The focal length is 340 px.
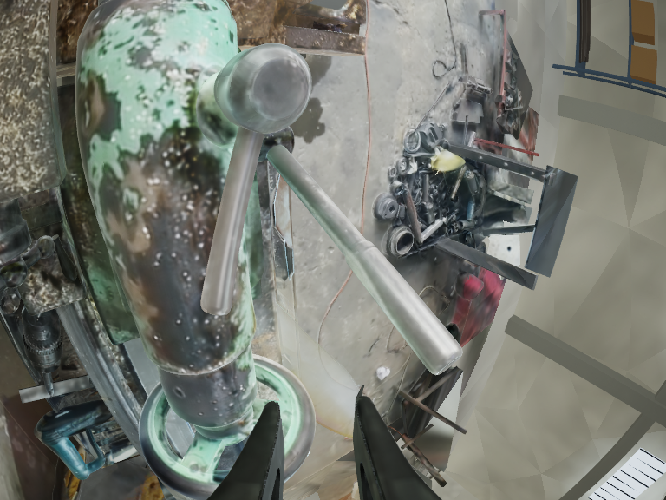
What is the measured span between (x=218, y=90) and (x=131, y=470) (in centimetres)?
187.0

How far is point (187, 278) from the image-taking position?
11.5 cm

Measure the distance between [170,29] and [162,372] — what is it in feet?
0.482

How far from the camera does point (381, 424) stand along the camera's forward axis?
0.078m

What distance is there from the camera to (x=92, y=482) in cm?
97.5

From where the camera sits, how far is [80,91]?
8.0 centimetres

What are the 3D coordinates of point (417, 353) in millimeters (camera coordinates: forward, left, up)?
(135, -36, -44)

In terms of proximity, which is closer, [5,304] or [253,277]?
[253,277]

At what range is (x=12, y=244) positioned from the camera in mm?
112

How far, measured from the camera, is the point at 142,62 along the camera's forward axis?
77mm

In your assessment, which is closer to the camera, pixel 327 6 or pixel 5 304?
pixel 327 6

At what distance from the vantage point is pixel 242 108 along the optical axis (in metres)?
0.076

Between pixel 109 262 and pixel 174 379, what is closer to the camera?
pixel 174 379

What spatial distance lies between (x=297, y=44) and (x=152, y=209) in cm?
16.8

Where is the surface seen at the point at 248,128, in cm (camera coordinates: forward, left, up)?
(8.1, 2.2, 3.1)

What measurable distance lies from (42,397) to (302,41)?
622 mm

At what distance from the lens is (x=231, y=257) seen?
8.8 cm
